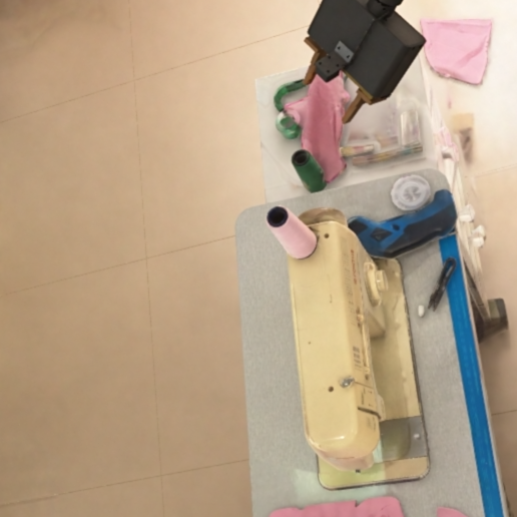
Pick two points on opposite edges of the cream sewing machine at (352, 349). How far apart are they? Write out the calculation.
Real size ≈ 44.5 cm
Opposite edges: (332, 208), (373, 485)
Size in the image = √((373 − 332)² + (485 − 208)²) = 280 px
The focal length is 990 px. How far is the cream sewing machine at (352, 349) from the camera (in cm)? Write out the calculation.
Depth = focal length × real size ÷ size in the image = 990 × 44.5 ÷ 280 = 157.3 cm
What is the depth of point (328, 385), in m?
1.440
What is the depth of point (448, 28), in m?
2.698
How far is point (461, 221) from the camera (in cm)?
207.7
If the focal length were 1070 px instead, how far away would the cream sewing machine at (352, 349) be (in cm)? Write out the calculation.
Depth = focal length × real size ÷ size in the image = 1070 × 44.5 ÷ 280 = 170.1 cm
